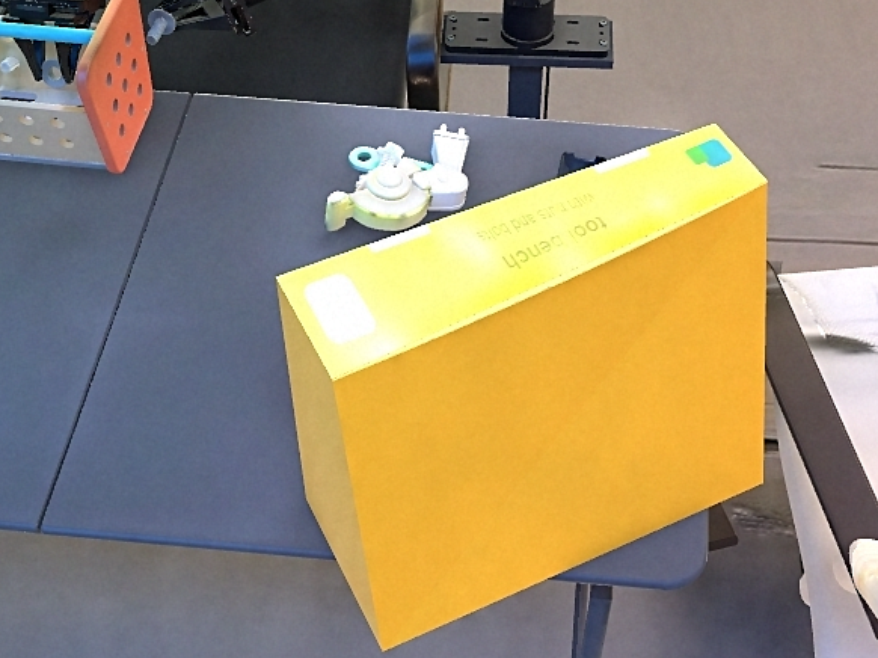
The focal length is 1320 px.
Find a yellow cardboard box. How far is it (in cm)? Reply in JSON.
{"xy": [466, 412], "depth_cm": 100.9}
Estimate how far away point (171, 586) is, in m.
1.943
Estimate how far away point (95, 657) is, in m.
1.872
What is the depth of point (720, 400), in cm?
114.6
